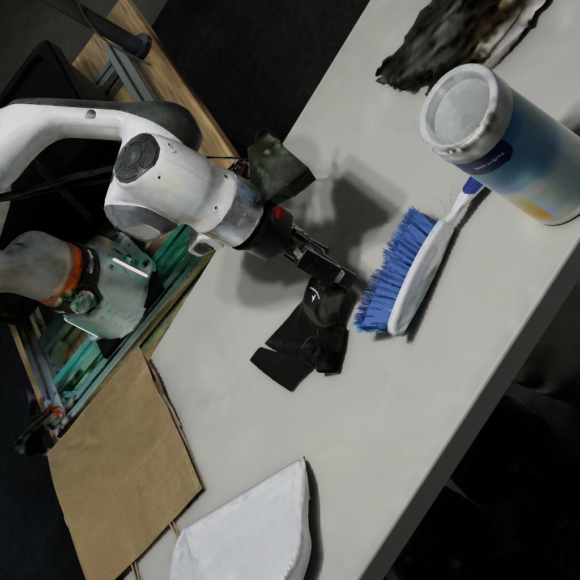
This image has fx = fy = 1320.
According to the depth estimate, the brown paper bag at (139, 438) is 1.99 meters from the camera.
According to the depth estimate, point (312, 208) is 1.91 meters from the camera.
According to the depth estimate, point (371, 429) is 1.67 meters from the camera.
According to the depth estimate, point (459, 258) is 1.66 meters from the camera.
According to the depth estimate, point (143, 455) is 1.97 meters from the camera.
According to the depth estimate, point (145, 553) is 1.90 meters from the camera.
